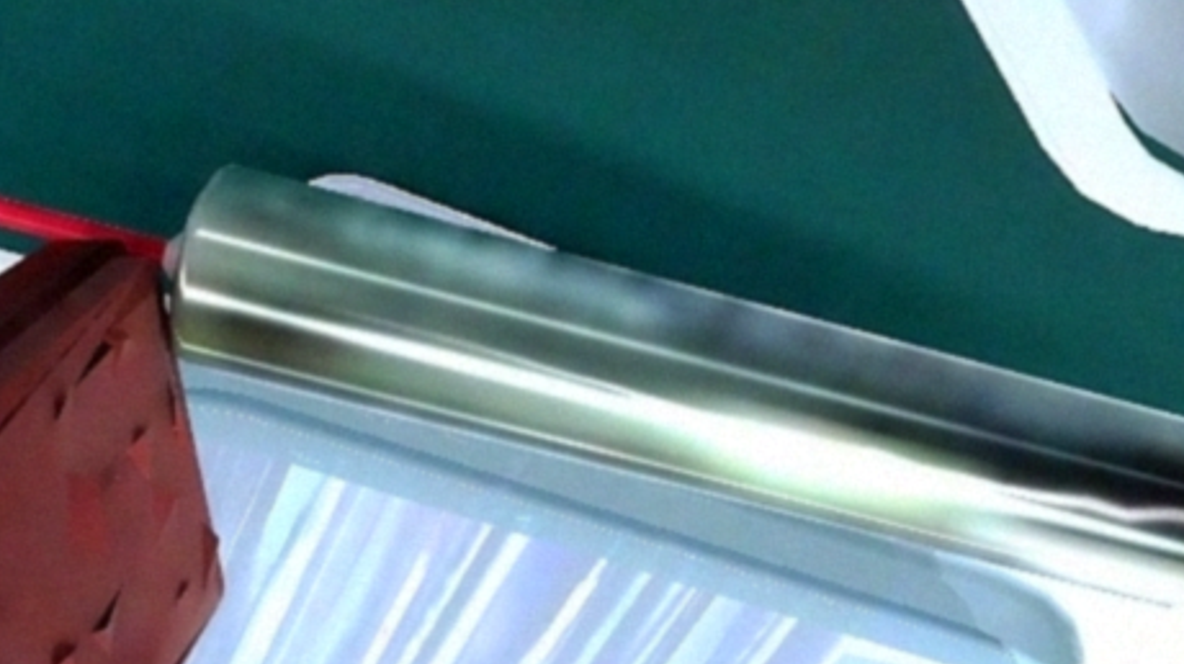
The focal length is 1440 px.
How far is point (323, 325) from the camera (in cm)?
7.5
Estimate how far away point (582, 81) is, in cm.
18.0
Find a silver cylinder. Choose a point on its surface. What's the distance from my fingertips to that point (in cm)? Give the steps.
Where the fingertips would meet: pixel (729, 415), depth ≈ 8.2 cm
Silver cylinder: pixel (441, 325), depth ≈ 7.6 cm
Ahead = object depth - fingertip depth = 7.6 - 8.2 = -0.6 cm
Right of the fingertips ≈ -1.5 cm
Down from the fingertips ≈ -0.5 cm
Total distance = √(ahead² + right² + down²) = √((-0.6)² + (-1.5)² + (-0.5)²) = 1.7 cm
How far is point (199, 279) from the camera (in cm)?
7.4
